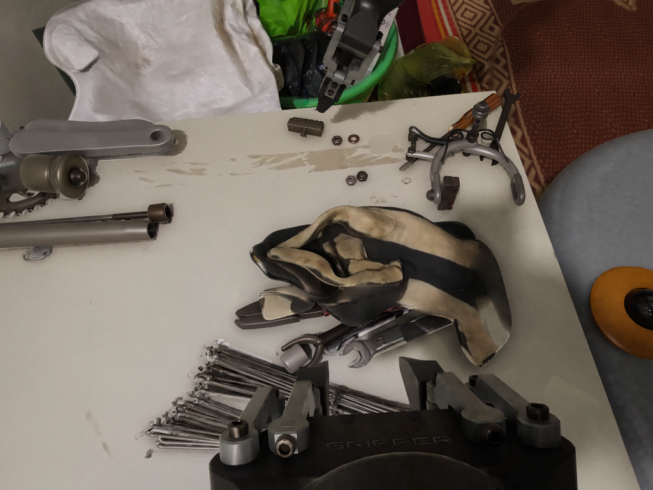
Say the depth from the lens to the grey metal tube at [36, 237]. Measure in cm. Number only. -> 43.4
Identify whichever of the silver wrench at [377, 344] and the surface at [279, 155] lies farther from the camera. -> surface at [279, 155]
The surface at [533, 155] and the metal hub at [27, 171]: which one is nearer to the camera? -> metal hub at [27, 171]
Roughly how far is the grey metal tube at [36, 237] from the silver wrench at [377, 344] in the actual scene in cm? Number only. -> 34.8
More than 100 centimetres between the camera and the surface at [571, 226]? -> No.
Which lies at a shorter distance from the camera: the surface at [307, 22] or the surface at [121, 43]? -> surface at [121, 43]
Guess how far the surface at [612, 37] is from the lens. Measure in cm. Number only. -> 100.7
